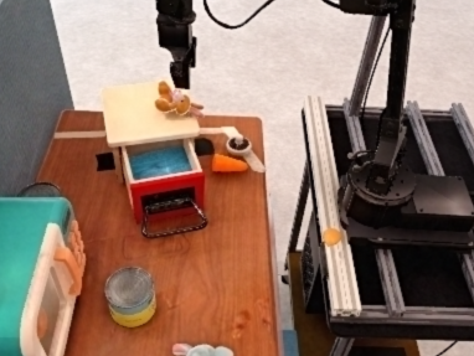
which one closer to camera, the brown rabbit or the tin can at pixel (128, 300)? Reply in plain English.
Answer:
The tin can is closer.
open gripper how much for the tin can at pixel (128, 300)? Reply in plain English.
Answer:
That'd be about 6.1 centimetres.
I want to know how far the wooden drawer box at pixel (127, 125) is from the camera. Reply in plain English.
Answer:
I'd say 83.6 centimetres.
